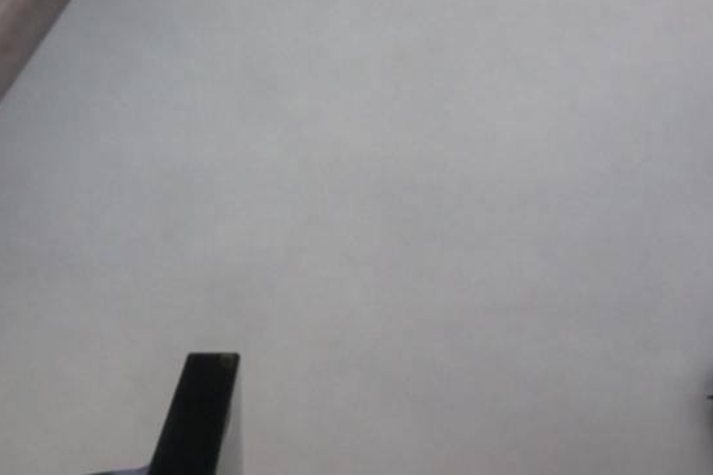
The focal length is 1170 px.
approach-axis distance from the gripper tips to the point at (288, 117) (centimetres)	11.2
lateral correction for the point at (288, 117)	left
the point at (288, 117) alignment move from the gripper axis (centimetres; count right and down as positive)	-4.3, -1.2
